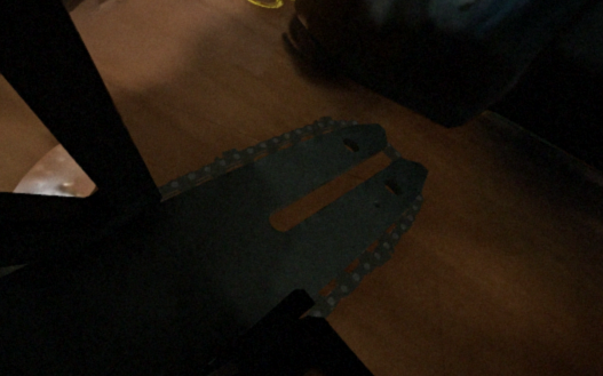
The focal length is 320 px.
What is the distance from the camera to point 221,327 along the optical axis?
6.6 cm

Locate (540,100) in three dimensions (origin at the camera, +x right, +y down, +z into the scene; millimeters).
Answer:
(128, -48, 182)

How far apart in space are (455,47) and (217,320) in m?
0.143

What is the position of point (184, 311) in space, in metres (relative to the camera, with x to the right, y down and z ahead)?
(-0.024, 0.025, 0.065)

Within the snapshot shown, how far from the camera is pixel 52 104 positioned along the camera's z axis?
39 mm

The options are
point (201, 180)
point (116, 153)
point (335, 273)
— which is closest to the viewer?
point (116, 153)

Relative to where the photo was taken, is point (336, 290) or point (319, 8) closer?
point (336, 290)

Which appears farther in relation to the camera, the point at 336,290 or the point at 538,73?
the point at 538,73

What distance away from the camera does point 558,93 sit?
0.174 m

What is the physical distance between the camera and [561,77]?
168 millimetres

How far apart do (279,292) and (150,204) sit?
0.035 meters

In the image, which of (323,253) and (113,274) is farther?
(323,253)

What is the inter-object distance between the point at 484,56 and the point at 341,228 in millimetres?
106

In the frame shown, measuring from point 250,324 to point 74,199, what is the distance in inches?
1.70

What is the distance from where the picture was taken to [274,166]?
9.6 centimetres

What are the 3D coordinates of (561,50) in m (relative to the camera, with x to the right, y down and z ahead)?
(0.093, -0.050, 0.122)

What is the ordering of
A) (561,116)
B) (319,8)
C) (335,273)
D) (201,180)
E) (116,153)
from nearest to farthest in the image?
(116,153)
(335,273)
(201,180)
(319,8)
(561,116)

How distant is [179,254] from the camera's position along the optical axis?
71 millimetres

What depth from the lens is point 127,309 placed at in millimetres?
62

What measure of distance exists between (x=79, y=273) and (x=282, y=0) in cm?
19.3

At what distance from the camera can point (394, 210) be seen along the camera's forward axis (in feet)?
0.338

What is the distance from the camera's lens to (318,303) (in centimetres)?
9.9

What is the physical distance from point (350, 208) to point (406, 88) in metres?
0.099
